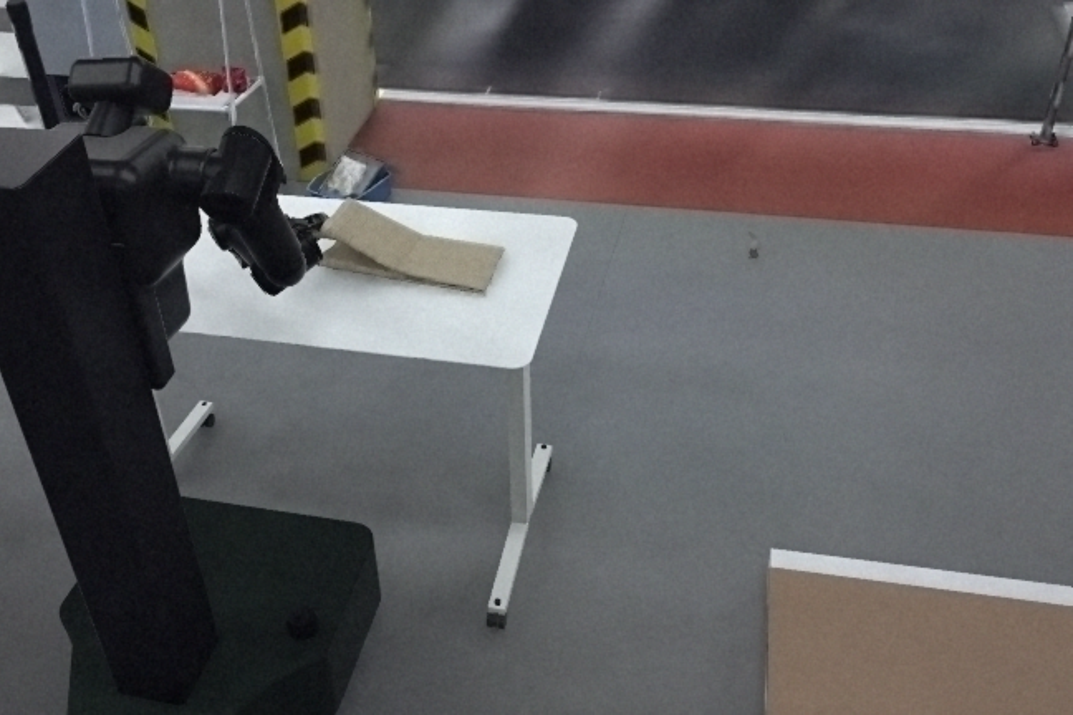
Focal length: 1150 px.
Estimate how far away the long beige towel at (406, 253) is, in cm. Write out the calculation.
Real span: about 39.1 cm
Opposite edges: (321, 226), (490, 281)
Span in the image = sqrt((490 - 321)^2 + (281 - 226)^2) = 178 px
Depth = focal length * real span / span in the image = 1150 * 39.1 / 178 = 252.6 cm
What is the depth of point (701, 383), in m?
3.45
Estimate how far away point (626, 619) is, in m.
2.74
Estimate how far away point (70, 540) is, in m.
2.01
